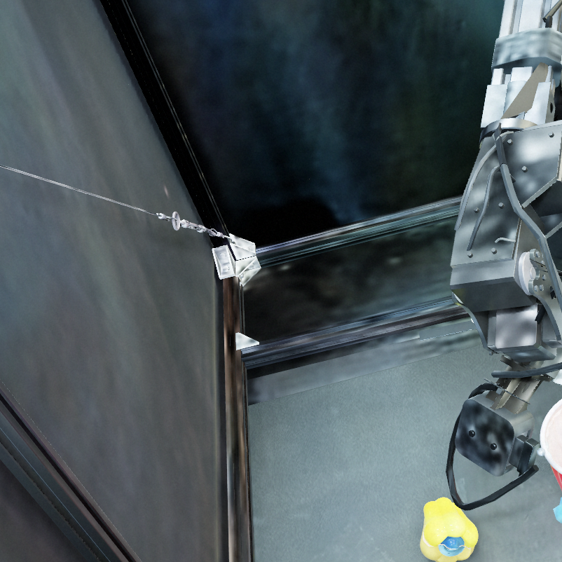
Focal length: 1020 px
Judging by the image, how wide do you think the yellow toy @ (444, 516) is? Answer in centimetres. Digits only.

4.3

depth from camera for the yellow toy @ (444, 516)
Answer in centimetres. Digits only.

91.9

